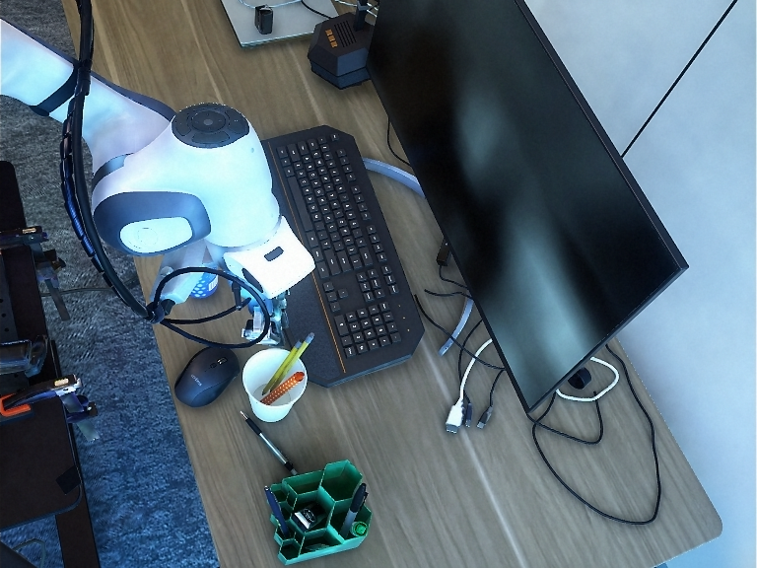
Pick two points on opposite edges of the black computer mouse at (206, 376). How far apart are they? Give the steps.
True span ≈ 6.7 cm
Edge pixels: (189, 361), (223, 391)
Apparent span = sqrt((223 - 189)^2 + (391 - 361)^2) = 45 px
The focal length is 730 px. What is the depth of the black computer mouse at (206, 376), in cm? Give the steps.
Distance = focal length * true span / apparent span = 730 * 6.7 / 45 = 108.7 cm
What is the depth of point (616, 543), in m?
1.09
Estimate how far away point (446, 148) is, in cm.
112.4
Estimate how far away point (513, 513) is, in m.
1.09
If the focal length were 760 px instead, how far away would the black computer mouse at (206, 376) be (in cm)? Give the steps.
Distance = focal length * true span / apparent span = 760 * 6.7 / 45 = 113.2 cm
